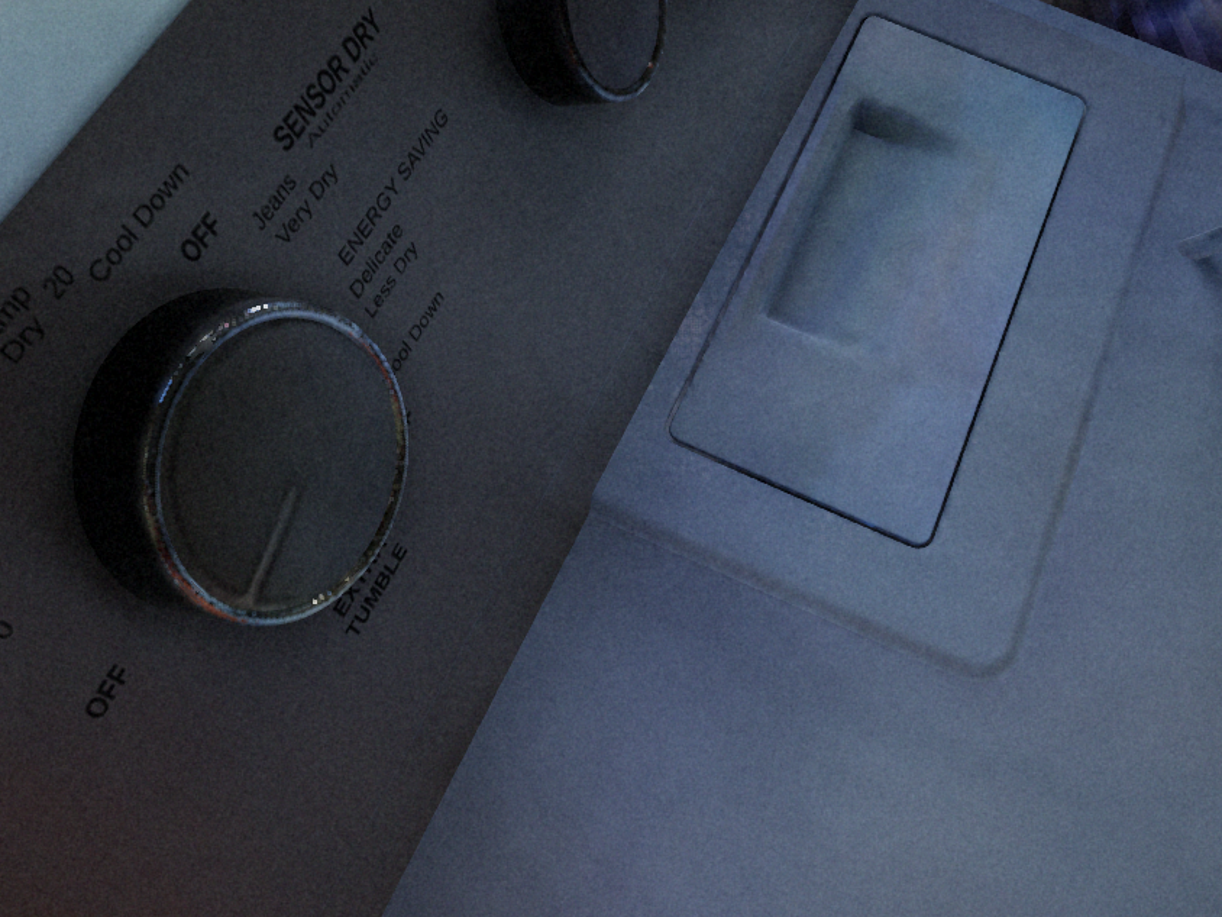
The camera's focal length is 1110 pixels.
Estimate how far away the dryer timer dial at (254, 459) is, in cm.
22.7
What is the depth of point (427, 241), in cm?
27.5
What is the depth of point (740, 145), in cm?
39.8
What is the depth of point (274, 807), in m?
0.265
